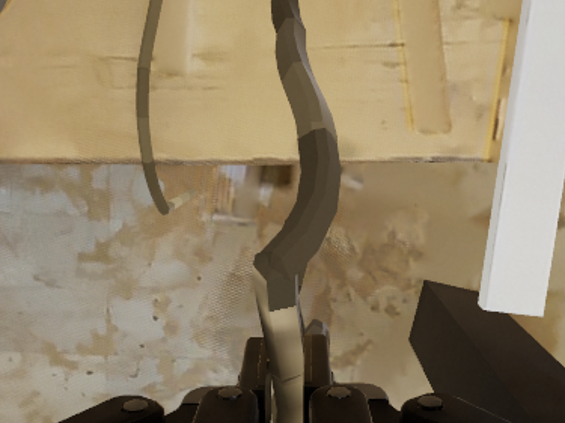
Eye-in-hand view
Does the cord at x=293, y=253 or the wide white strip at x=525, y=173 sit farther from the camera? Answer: The wide white strip.
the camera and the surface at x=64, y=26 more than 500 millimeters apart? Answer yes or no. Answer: Yes.
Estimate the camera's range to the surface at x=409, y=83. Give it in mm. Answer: 608 millimeters.
